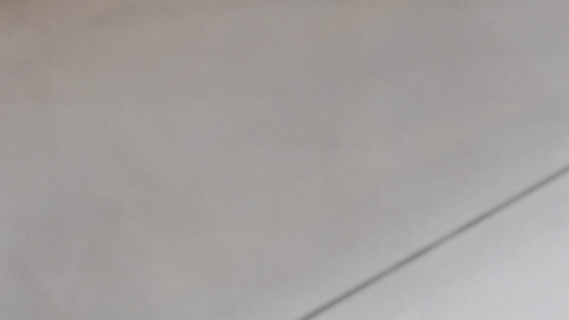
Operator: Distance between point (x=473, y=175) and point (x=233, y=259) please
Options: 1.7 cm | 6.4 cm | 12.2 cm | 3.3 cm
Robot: 3.3 cm
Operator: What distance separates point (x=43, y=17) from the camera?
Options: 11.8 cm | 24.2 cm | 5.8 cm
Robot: 11.8 cm
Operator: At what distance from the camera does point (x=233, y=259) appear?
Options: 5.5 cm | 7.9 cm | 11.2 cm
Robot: 11.2 cm
